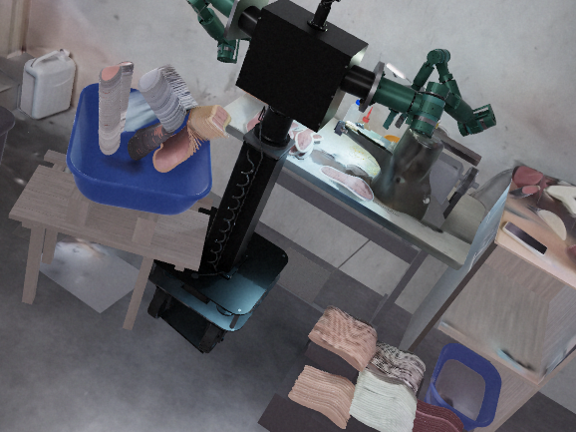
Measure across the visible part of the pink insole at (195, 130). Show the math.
Real size ~ 35.7 cm
Edges: (153, 154), (229, 112)
Size in pixels = sqrt((229 - 153)**2 + (154 - 112)**2) = 87 px
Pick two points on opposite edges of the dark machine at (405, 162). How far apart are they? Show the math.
Real size ~ 53.6 cm
Edges: (337, 121), (451, 189)
Size in pixels = sqrt((451 - 337)**2 + (189 - 121)**2) = 133 px
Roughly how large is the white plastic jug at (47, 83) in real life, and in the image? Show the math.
Real size ~ 37.2 cm
Edges: (45, 116), (51, 50)
Size in pixels = sqrt((51 - 45)**2 + (116 - 50)**2) = 66 px
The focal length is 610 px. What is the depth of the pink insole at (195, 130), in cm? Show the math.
Depth = focal length * real size / size in pixels = 610 * 35.7 / 87 = 250.3 cm
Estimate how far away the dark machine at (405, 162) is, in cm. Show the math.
Depth = focal length * real size / size in pixels = 610 * 53.6 / 133 = 245.8 cm
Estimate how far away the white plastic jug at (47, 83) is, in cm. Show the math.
Depth = focal length * real size / size in pixels = 610 * 37.2 / 66 = 343.8 cm
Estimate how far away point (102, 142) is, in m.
2.363
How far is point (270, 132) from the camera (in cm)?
210.6
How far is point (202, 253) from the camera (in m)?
2.495
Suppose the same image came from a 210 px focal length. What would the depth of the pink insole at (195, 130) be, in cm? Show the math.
Depth = focal length * real size / size in pixels = 210 * 35.7 / 87 = 86.2 cm
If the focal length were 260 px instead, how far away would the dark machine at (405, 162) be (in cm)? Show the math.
Depth = focal length * real size / size in pixels = 260 * 53.6 / 133 = 104.8 cm
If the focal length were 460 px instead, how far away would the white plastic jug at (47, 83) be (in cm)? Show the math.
Depth = focal length * real size / size in pixels = 460 * 37.2 / 66 = 259.3 cm
